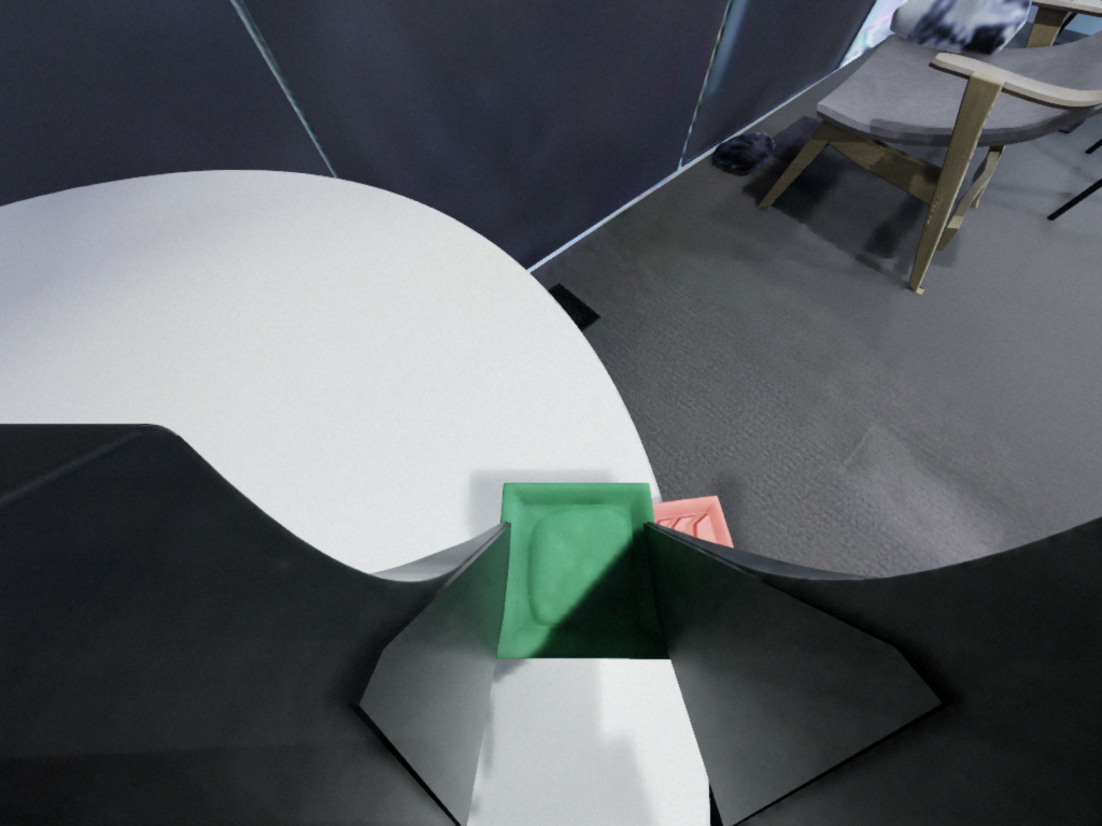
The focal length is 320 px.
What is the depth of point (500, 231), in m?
1.115
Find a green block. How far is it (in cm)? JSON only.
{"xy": [602, 590], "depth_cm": 10.5}
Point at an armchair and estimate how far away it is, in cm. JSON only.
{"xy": [930, 104], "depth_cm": 110.3}
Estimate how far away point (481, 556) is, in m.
0.072
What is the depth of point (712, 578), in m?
0.068
